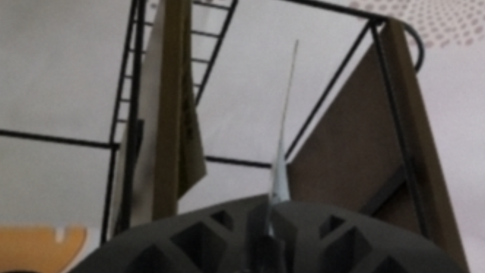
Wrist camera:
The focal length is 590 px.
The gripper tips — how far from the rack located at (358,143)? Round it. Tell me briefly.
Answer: Roughly 25 cm.
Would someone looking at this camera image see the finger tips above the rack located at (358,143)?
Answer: No.
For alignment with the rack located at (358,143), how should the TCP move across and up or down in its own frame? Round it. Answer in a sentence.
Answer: It's 4 cm to the right and 7 cm down in the gripper's frame.
